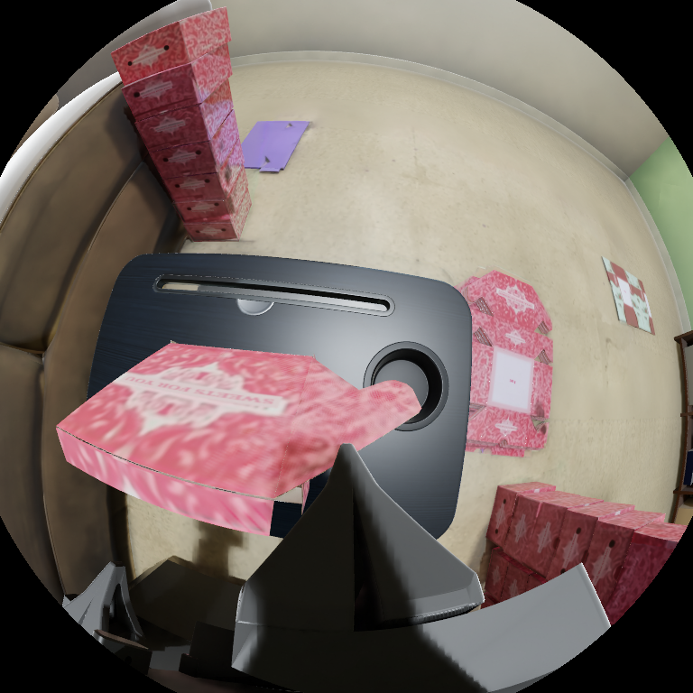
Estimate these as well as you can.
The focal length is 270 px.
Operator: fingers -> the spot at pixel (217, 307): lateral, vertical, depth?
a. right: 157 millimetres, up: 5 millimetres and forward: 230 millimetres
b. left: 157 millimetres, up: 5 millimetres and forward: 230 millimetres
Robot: b.
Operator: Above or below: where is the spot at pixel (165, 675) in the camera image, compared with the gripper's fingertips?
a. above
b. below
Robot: b.
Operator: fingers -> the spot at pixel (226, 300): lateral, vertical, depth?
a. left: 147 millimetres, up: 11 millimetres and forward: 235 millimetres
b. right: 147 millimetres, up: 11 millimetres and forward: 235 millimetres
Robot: a.
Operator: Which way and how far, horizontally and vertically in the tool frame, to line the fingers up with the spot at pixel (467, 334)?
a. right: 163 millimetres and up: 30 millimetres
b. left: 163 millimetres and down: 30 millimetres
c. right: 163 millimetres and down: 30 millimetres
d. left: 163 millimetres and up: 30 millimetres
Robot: c.
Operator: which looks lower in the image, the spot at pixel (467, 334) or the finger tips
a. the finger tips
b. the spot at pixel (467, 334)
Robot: a.
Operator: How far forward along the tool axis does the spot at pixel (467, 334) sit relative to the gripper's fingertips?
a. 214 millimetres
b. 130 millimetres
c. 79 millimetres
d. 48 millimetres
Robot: a.
